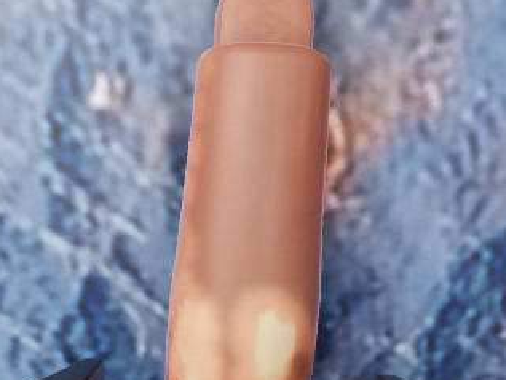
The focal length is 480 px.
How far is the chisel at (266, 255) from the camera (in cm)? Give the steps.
Actual size ≈ 2.9 cm
Opposite edges: (177, 248), (320, 260)
Apparent size = √((320 − 177)² + (260 − 248)²) = 144 px
Depth = focal length × actual size ÷ apparent size = 480 × 2.9 ÷ 144 = 9.7 cm
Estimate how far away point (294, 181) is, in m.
0.090
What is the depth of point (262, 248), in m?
0.090
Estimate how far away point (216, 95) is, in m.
0.089
